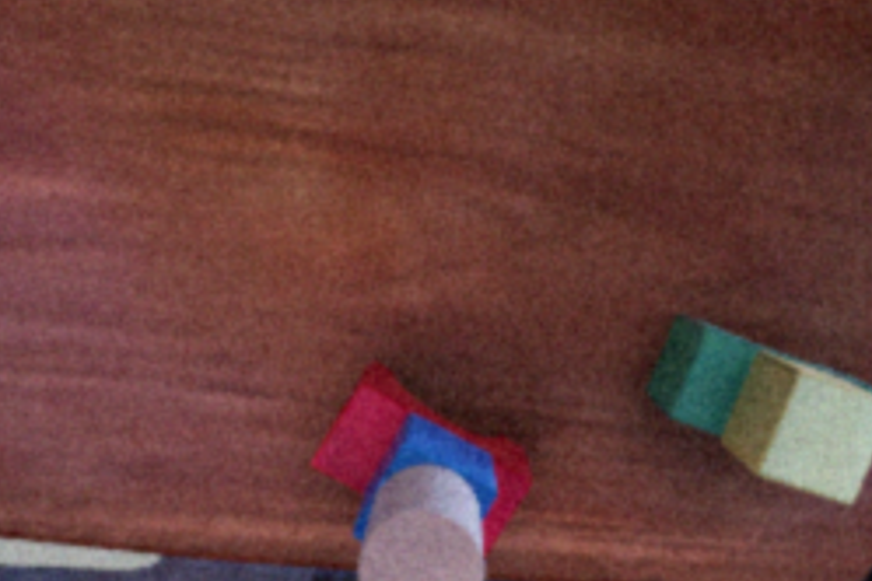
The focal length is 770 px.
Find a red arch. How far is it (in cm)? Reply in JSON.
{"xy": [348, 446], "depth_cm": 22.9}
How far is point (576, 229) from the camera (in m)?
0.26
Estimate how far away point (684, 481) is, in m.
0.27
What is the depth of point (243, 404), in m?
0.26
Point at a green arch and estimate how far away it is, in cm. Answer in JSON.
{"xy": [684, 386], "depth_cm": 23.1}
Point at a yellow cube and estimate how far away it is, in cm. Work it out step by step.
Pixel: (793, 449)
Opposite edges: (782, 482), (827, 374)
Span in the image = √((827 − 782)² + (482 − 374)²) = 117 px
Real span ≈ 3.1 cm
Depth = focal length × real span / span in the image = 770 × 3.1 / 117 = 20.4 cm
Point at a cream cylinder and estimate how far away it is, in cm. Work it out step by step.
Pixel: (407, 509)
Opposite edges: (361, 547), (482, 547)
Span in the image = 482 − 361 = 121 px
Real span ≈ 2.7 cm
Depth = focal length × real span / span in the image = 770 × 2.7 / 121 = 17.2 cm
